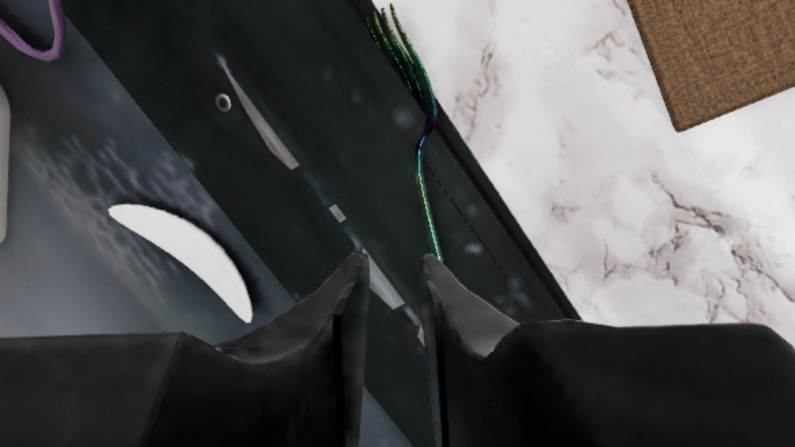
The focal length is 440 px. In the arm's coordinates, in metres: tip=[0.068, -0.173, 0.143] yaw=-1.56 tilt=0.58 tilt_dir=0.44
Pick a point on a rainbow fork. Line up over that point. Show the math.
Rainbow fork: at (428, 96)
Going straight down, the gripper lands at: (442, 177)
Gap right in the picture ~ -0.007 m
Gap up in the picture ~ 0.039 m
Picture right, in the arm's axes = (cos(yaw), sin(yaw)) = (cos(-1.56), sin(-1.56)) = (0.011, -1.000)
Picture up, in the arm's axes = (-sin(yaw), cos(yaw)) = (1.000, 0.011)
Move = gap right * picture right + gap up * picture up = -0.007 * (0.011, -1.000) + 0.039 * (1.000, 0.011) = (0.039, 0.007) m
Target = tip + move = (0.068, -0.173) + (0.039, 0.007) = (0.107, -0.166) m
Length of the move = sqrt(0.039**2 + 0.007**2) = 0.040 m
Lined up before moving (within 0.02 m)? 0.040 >= 0.02, so no
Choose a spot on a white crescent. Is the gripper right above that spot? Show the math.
White crescent: at (146, 218)
Going straight down, the gripper lands at: (442, 177)
Gap right in the picture ~ -0.180 m
Gap up in the picture ~ -0.030 m
Picture right, in the arm's axes = (cos(yaw), sin(yaw)) = (cos(-1.56), sin(-1.56)) = (0.011, -1.000)
Picture up, in the arm's axes = (-sin(yaw), cos(yaw)) = (1.000, 0.011)
Move = gap right * picture right + gap up * picture up = -0.180 * (0.011, -1.000) + (-0.030) * (1.000, 0.011) = (-0.032, 0.180) m
Target = tip + move = (0.068, -0.173) + (-0.032, 0.180) = (0.036, 0.007) m
Length of the move = sqrt((-0.032)**2 + 0.180**2) = 0.183 m
Lined up (within 0.02 m)? 0.183 >= 0.02, so no
